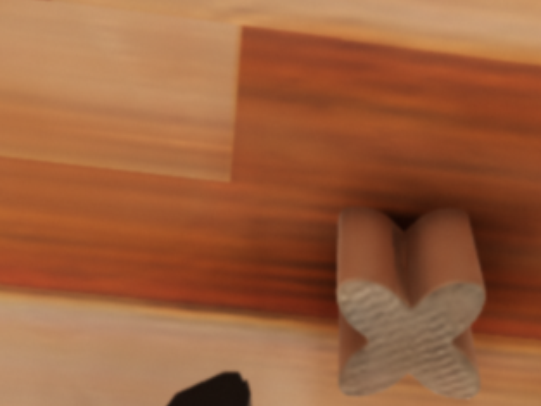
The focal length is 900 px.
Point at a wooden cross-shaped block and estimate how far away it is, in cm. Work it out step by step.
Location: (420, 311)
Endpoints: (337, 301), (483, 303)
Size in the image = √((483 - 337)² + (303 - 301)²) = 146 px
Physical size ≈ 2.4 cm
Depth = focal length × physical size / size in the image = 900 × 2.4 / 146 = 14.8 cm
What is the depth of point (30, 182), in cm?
16.5
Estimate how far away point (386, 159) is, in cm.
16.5
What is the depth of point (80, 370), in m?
0.186
